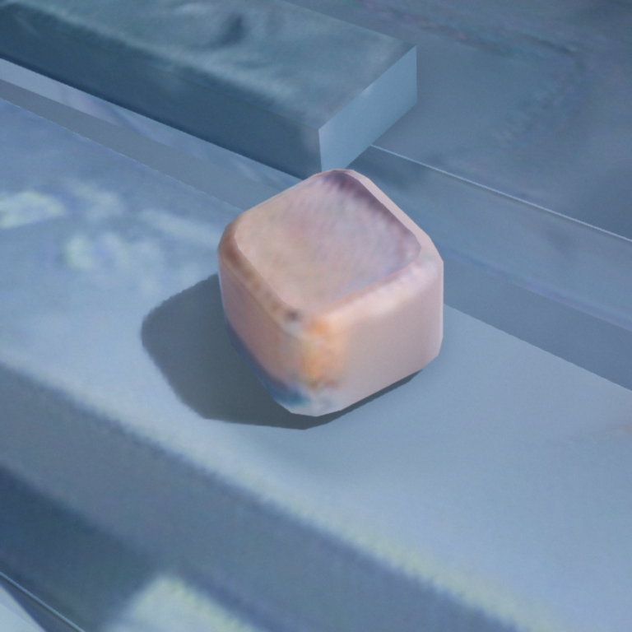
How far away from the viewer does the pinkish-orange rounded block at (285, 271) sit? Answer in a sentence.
The distance from the camera to the pinkish-orange rounded block at (285, 271) is 0.319 m.
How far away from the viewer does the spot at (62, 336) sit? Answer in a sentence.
The distance from the camera to the spot at (62, 336) is 0.358 m.
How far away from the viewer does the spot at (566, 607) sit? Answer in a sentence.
The distance from the camera to the spot at (566, 607) is 0.289 m.
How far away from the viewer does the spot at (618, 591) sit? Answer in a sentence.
The distance from the camera to the spot at (618, 591) is 0.291 m.
